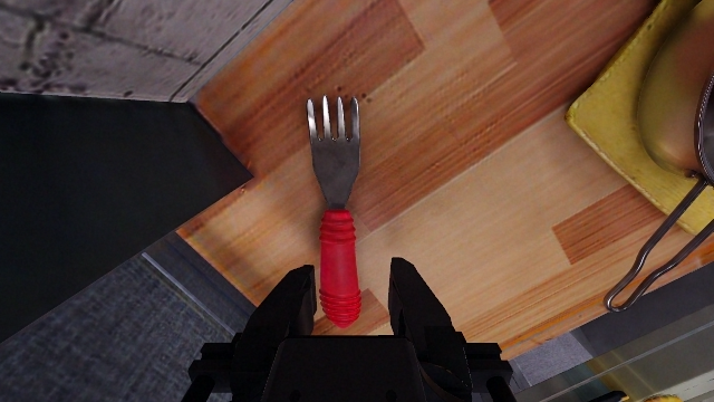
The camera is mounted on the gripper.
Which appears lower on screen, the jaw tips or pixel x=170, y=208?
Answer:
the jaw tips
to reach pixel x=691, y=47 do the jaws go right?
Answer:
yes
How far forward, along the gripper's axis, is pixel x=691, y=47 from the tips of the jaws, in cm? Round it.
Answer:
~1 centimetre
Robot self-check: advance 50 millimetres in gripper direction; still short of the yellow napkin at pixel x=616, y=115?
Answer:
no
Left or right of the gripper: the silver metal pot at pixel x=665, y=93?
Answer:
right
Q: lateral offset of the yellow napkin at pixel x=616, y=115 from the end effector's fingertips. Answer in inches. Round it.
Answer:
right 5 inches
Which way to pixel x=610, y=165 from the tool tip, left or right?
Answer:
right
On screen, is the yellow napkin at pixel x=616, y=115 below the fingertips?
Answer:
no
